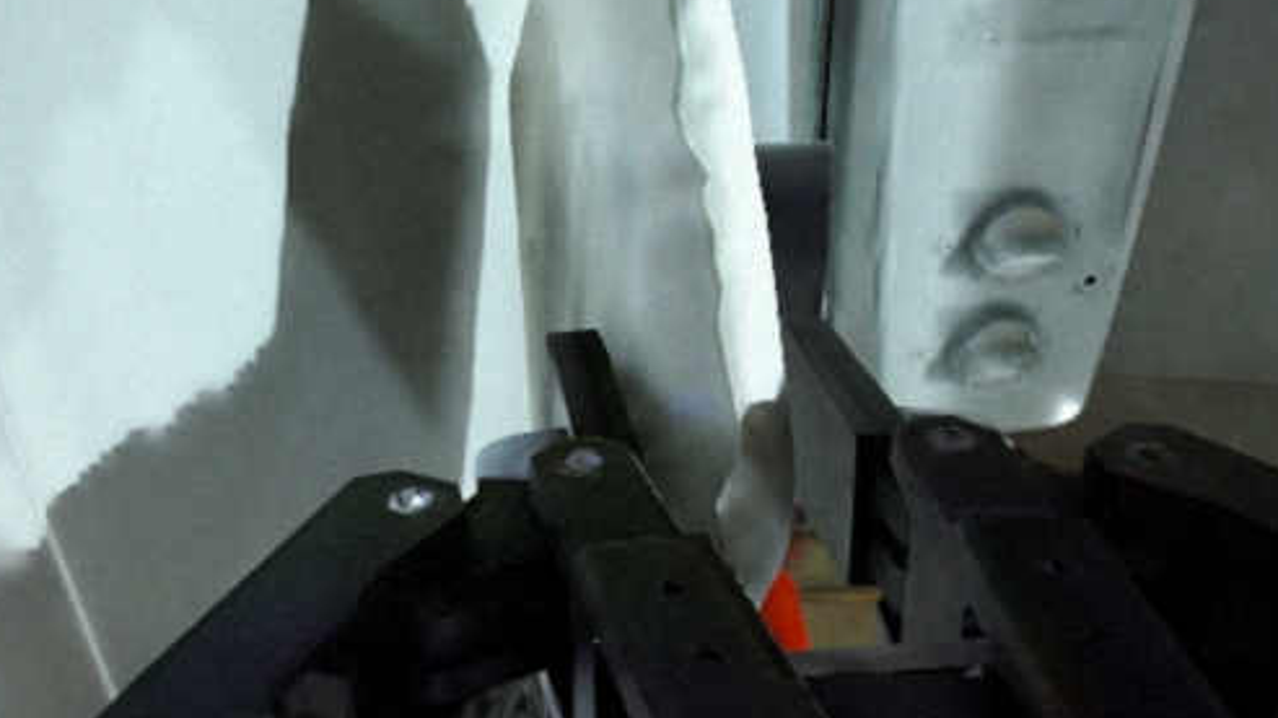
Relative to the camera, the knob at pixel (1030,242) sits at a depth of 63.6 centimeters.
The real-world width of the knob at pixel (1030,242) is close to 4.7 centimeters.
